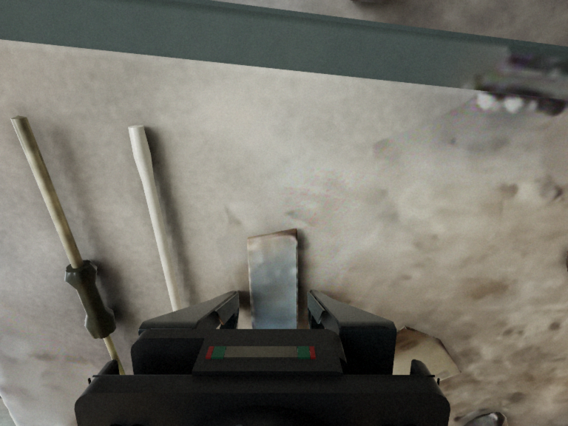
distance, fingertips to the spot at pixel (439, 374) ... 5.5 inches
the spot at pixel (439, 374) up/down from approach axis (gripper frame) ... 2.7 inches down
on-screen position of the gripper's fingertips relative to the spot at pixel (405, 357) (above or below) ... above
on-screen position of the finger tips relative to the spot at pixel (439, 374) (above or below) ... above
